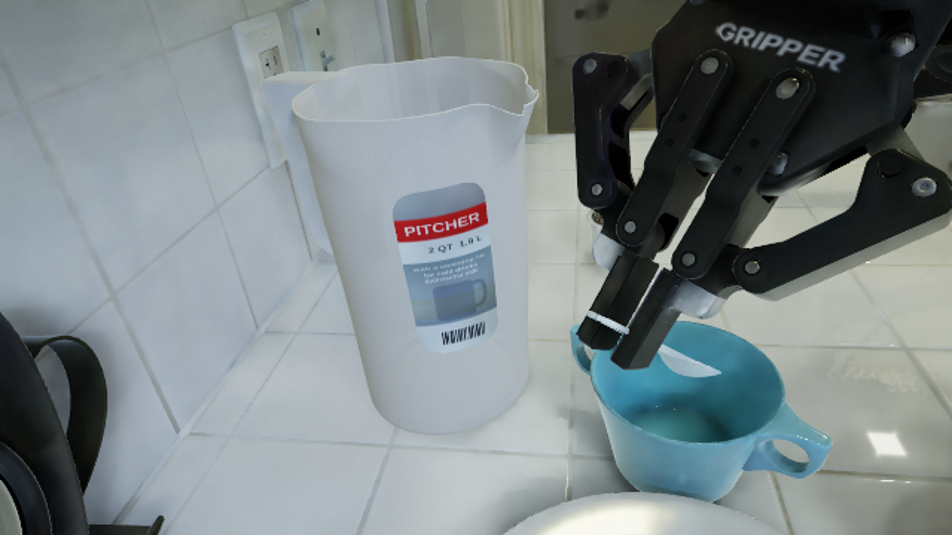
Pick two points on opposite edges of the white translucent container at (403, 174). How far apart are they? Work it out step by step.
Real span ≈ 23.7 cm
Edge pixels: (396, 62), (433, 435)
Apparent span = √((433 − 396)² + (435 − 62)²) = 375 px
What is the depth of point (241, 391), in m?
0.44
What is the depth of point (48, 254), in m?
0.31
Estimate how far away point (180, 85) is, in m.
0.41
